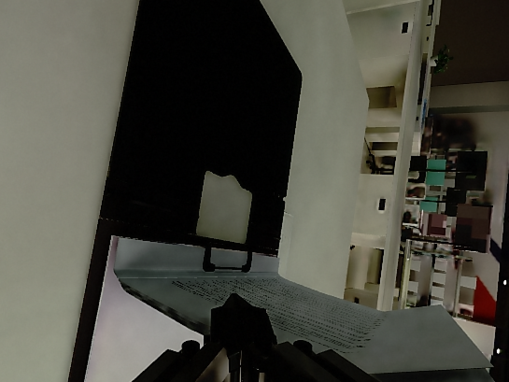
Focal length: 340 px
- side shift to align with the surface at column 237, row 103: Right by 0.014 m.
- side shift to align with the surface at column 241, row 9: Right by 0.017 m.
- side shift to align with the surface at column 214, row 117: Left by 0.010 m.
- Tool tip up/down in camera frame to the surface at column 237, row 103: Up.
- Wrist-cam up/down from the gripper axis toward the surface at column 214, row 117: Up.
